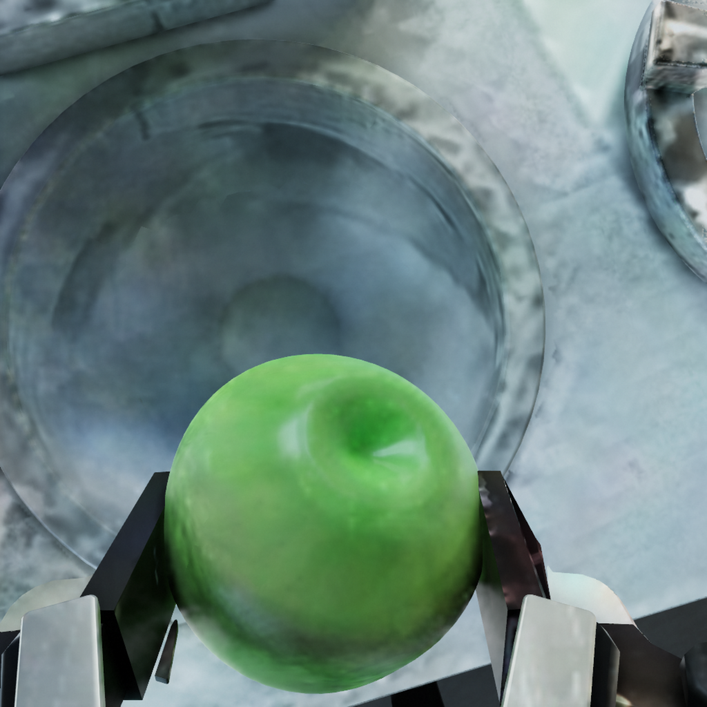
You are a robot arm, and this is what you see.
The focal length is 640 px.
Tell me how far into the scene the point at 68,128 sits, measured from the camera. Give it in inches. Roughly is fine. Tell me briefly.
About 7 inches.
Please compare the point at 80,28 and the green apple seen at 347,472 and say which is nearer to the camera. Reply in plain English.
The green apple seen at 347,472, by the look of it.
what is distance between the point at 688,451 and the green apple seen at 347,472
Give it in inches. Roughly is fine. Tell me briefly.
5 inches
The point at 616,262 is how far from the camera, in inches? Roughly is fine. Tell me briefly.
Roughly 7 inches from the viewpoint.
When you look at this picture and think about how far things are from the camera, which would you say is nearer, the point at 688,451 or the point at 382,293? Answer in a sentence.
Pretty sure it's the point at 688,451.
